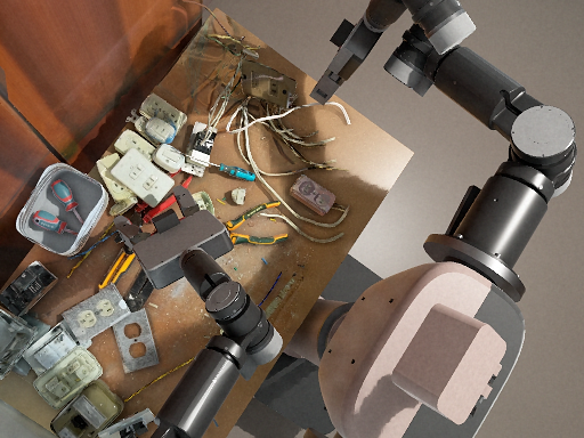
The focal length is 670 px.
The grey-white electrical box at (37, 357) has a depth from the camera of 4.3 feet.
The gray outlet cover plate at (97, 315) has a depth from the camera of 4.4 feet.
The green orange cutters at (240, 220) has a depth from the camera of 4.6 feet.
The black circuit breaker at (15, 295) has a depth from the camera of 4.2 feet.
